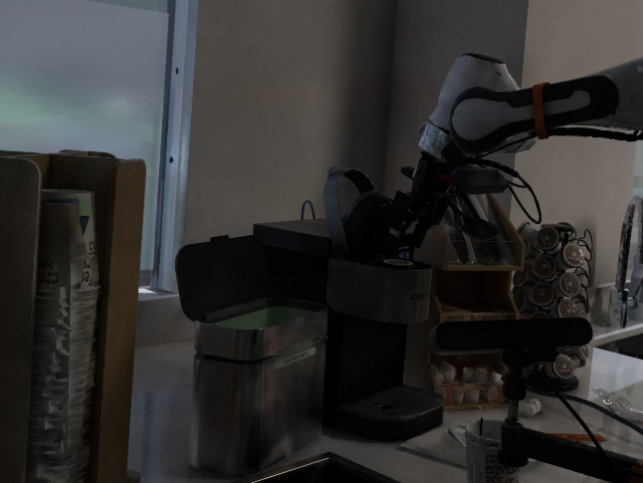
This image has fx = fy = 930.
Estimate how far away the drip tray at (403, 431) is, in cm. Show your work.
Physical span ≈ 19.5 cm
Opposite edges: (334, 426), (442, 422)
Apparent span = sqrt((442 - 334)^2 + (426 - 422)^2) = 108 px
Distance = focal length * physical span / apparent span = 930 * 19.5 / 108 = 167.9 cm
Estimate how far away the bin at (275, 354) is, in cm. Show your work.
Physical span ≈ 38.4 cm
Opposite edges: (248, 235), (264, 469)
Apparent span = sqrt((264 - 248)^2 + (469 - 235)^2) = 235 px
Distance = focal length * physical span / apparent span = 930 * 38.4 / 235 = 152.0 cm
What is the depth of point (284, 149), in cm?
227.3
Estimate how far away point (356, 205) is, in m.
1.57
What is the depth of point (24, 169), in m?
1.03
